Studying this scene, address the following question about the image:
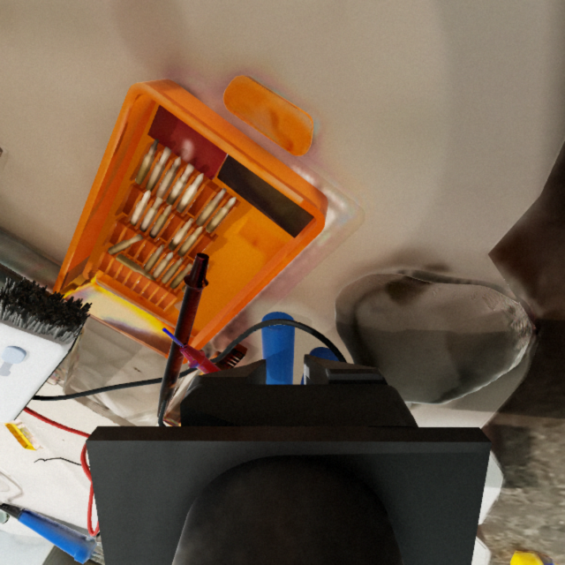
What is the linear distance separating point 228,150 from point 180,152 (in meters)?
0.031

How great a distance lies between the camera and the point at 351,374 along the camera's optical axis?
0.114 metres

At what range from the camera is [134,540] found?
9.4cm

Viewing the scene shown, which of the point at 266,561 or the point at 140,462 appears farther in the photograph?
the point at 140,462

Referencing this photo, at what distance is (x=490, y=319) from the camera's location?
0.151 m

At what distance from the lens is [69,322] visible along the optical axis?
0.171 m

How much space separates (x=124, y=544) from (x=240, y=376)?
5.4cm

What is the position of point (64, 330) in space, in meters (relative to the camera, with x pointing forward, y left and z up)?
(0.170, 0.107, -0.024)

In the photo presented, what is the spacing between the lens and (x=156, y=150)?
14.4 cm

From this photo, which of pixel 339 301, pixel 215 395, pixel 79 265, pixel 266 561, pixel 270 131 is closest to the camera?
pixel 266 561

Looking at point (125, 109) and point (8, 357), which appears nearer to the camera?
point (125, 109)

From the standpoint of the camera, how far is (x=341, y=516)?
2.87 inches

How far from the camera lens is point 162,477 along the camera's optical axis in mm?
89

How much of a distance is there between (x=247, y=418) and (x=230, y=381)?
0.62 inches

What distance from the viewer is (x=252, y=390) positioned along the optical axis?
0.364ft

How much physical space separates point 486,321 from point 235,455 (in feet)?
0.401

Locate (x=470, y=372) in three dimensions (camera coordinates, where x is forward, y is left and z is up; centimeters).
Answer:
(16.3, -8.9, -4.3)

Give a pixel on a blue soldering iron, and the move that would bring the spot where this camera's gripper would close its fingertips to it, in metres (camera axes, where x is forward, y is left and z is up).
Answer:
(83, 543), offset (0.243, 0.254, -0.283)
